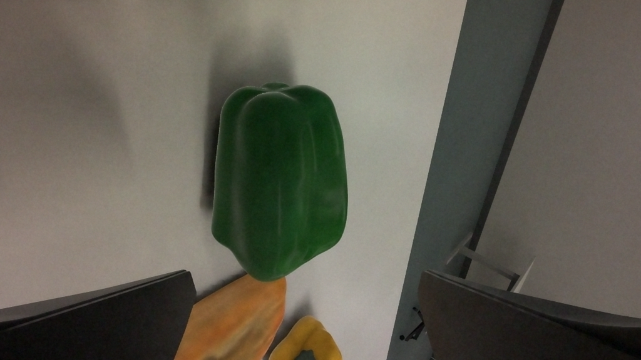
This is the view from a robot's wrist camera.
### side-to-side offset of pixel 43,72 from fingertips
Left 9 cm.

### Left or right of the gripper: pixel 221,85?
Left.

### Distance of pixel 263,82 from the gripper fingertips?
12 cm.

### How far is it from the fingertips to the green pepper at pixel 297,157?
6 cm.

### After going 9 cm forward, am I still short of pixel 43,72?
No.

